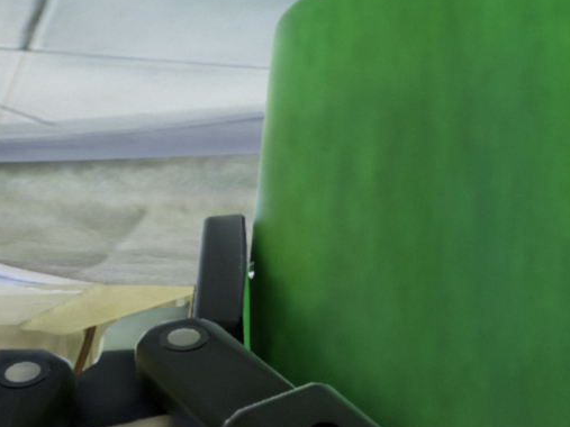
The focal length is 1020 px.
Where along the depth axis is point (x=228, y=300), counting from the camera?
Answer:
Roughly 13.6 cm.
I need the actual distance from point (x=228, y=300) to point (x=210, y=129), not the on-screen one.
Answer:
I get 14.9 cm.
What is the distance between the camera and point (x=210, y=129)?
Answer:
Looks like 28.0 cm.
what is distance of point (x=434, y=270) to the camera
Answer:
Around 12.9 cm.
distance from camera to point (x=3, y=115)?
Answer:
It's roughly 25.6 cm from the lens.
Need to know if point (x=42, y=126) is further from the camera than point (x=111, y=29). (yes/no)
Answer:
Yes.
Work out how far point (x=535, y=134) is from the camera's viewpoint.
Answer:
Looks like 13.3 cm.
